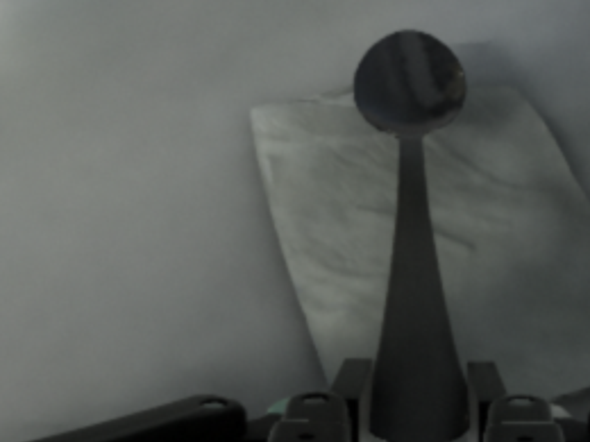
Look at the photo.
Question: Say which is nearer to the lens: point (x=380, y=166) or point (x=436, y=343). Answer in a sentence.
Answer: Point (x=436, y=343) is closer to the camera.

Question: Give me the range from the camera to point (x=577, y=352). Tell me briefly.
Answer: 22 cm or so.

Question: camera to point (x=443, y=257) distance pls
Tell me briefly.
Answer: Somewhere near 25 cm.

Question: Say the depth of point (x=582, y=96). Answer in a sentence.
Answer: I'd estimate 31 cm.

Question: Guess how far point (x=523, y=87) is from the lens. Tell me briefly.
Answer: 32 cm from the camera.

Question: I want to know how far point (x=257, y=116) is from the camera. Answer in a sentence.
Answer: I'd say 31 cm.

